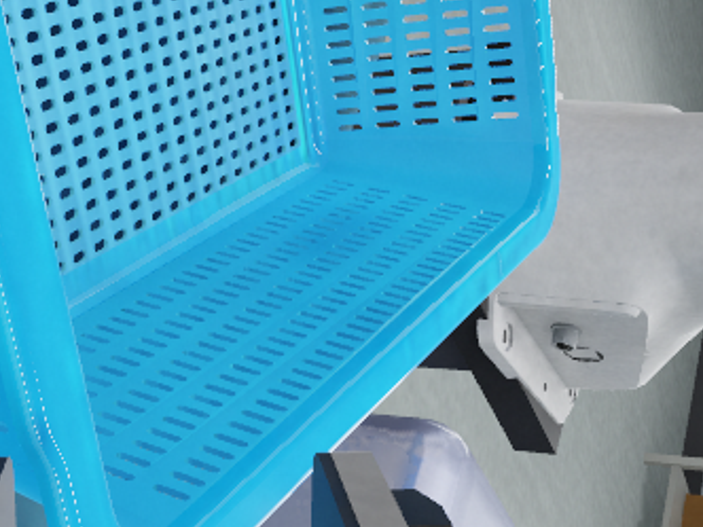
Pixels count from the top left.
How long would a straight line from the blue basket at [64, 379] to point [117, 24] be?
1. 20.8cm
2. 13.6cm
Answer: 1.
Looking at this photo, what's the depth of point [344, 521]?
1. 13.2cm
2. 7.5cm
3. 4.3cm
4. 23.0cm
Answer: 1.
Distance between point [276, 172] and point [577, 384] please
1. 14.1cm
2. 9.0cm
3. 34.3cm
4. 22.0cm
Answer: 3.
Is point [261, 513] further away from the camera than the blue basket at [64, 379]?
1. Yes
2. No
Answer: 1.
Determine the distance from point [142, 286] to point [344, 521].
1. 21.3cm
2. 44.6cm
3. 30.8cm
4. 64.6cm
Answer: 3.
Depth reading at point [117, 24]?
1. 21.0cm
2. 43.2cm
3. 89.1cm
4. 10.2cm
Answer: 2.
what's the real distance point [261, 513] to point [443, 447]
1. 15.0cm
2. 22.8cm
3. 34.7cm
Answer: 3.
